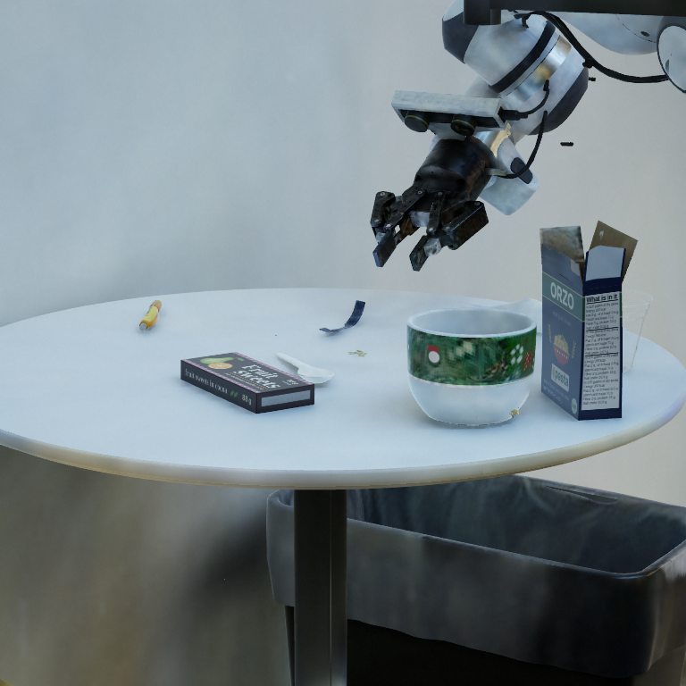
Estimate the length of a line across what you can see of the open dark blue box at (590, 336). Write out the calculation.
Actual span ~ 16.1 cm
Edges: (589, 249), (591, 419)
Span in the image = sqrt((591 - 589)**2 + (419 - 249)**2) = 170 px
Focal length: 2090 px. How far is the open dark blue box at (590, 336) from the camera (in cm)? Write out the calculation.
Distance from the camera = focal length * actual span / span in the image = 2090 * 16.1 / 170 = 197.9 cm
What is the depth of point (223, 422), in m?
1.917
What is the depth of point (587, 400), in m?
1.927
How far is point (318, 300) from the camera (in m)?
2.438
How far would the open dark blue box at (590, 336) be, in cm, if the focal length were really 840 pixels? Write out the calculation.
Distance from the camera = focal length * actual span / span in the image = 840 * 16.1 / 170 = 79.6 cm
